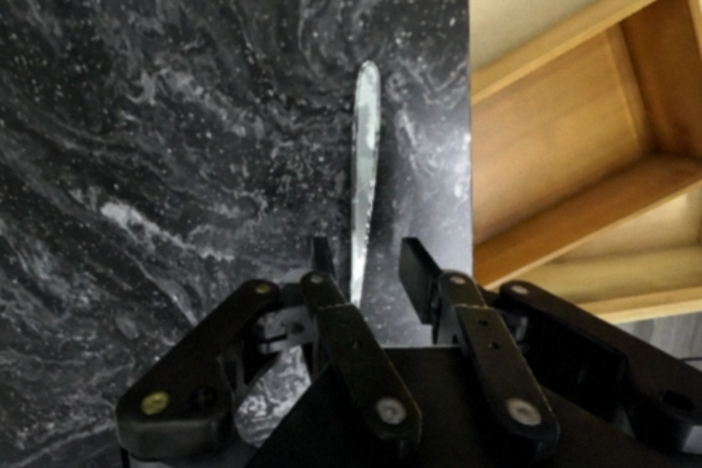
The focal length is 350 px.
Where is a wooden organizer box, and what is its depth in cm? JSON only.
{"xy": [571, 159], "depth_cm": 31.9}
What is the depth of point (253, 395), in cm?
20.9
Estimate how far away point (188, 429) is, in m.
0.069
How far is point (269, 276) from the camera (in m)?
0.186
